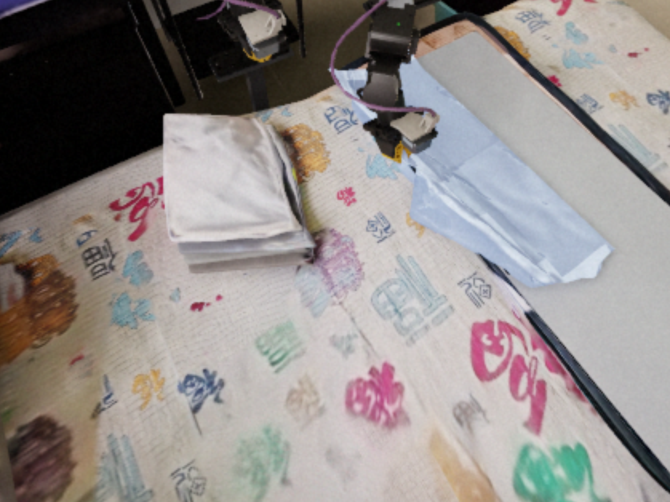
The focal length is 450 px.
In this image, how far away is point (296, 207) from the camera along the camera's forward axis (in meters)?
0.91

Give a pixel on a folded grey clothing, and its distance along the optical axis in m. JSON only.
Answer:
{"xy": [287, 261], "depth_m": 0.882}

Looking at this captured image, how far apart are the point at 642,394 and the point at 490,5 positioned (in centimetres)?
126.2

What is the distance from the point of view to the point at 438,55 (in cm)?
112.8

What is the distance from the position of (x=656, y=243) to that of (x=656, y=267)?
0.05 m

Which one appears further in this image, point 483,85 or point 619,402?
point 483,85

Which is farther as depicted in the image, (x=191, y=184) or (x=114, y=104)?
(x=114, y=104)

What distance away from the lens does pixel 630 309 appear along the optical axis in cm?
89.6

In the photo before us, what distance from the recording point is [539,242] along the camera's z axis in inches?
36.00

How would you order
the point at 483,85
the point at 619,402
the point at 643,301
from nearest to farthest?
the point at 619,402 < the point at 643,301 < the point at 483,85

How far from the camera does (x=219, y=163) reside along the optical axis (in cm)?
87.8

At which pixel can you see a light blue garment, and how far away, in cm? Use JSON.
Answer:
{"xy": [469, 197], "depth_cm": 91.2}

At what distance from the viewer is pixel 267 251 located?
86.6cm

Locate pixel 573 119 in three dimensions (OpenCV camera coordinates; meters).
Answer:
(0.565, -0.320, 1.065)

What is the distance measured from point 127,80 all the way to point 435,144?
0.69 meters

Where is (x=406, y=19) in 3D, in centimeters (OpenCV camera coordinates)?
(12.0, -38.9, 71.6)

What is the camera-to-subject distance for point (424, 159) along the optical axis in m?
0.92

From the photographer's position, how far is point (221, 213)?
0.84 metres

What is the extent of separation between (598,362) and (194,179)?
81.8 centimetres
